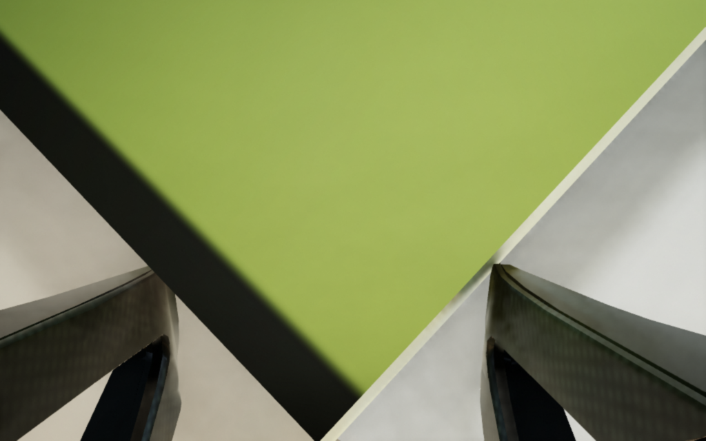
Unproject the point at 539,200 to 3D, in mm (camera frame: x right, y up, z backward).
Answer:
(24, 3, -80)

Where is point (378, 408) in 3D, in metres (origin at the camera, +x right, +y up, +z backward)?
(0.005, -0.039, -0.129)

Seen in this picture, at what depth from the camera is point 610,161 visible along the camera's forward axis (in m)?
0.147

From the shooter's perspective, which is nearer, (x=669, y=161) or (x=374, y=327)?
(x=374, y=327)

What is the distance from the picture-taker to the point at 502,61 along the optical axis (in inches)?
3.43

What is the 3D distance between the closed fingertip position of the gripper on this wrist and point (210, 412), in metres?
0.077

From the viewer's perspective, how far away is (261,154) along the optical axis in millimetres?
83

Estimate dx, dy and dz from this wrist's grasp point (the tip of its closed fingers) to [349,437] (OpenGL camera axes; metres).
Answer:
(0.004, -0.032, -0.030)

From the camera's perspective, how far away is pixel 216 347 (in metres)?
0.163

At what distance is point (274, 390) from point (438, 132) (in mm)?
40

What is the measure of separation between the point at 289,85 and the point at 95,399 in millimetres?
112

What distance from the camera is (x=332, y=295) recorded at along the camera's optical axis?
7.6 centimetres

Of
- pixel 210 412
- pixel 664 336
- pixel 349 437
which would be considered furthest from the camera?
pixel 210 412

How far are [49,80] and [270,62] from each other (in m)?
0.031

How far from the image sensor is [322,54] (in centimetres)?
8.8

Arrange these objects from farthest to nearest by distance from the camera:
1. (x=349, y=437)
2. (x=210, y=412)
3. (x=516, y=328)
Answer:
(x=210, y=412)
(x=349, y=437)
(x=516, y=328)

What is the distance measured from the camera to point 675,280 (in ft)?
0.450

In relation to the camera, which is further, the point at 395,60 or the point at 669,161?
the point at 669,161

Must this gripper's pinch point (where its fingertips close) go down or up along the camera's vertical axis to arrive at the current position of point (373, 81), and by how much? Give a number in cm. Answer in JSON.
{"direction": "up", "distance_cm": 3.2}

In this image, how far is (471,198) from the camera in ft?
0.264

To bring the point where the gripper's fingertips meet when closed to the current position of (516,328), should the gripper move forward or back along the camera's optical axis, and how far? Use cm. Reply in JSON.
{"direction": "back", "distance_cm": 2.1}

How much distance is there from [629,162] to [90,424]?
0.126m

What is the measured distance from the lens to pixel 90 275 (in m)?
0.170

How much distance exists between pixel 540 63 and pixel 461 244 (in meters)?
0.029

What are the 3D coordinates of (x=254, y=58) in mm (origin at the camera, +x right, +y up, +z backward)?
(-14, 23, -88)
